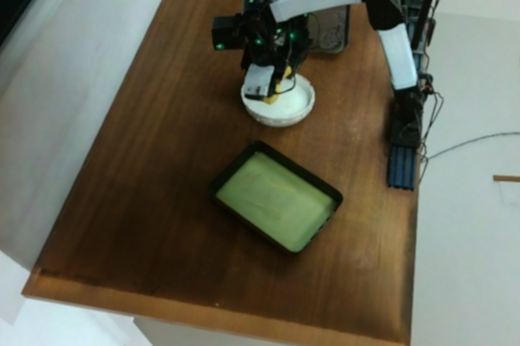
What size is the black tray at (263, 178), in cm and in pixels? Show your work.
True size ≈ 26.5 cm
Opposite edges: (230, 162), (322, 228)
Size in the image = √((322 - 230)² + (228 - 162)²) = 113 px
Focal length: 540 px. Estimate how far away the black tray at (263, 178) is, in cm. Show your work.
Distance from the camera = focal length · true size / size in the image = 540 · 26.5 / 113 = 126.6 cm
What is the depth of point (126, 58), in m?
1.474
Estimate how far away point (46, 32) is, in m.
1.083
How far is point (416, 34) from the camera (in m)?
1.439
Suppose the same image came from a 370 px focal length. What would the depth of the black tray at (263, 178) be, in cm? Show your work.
Distance from the camera = focal length · true size / size in the image = 370 · 26.5 / 113 = 86.8 cm
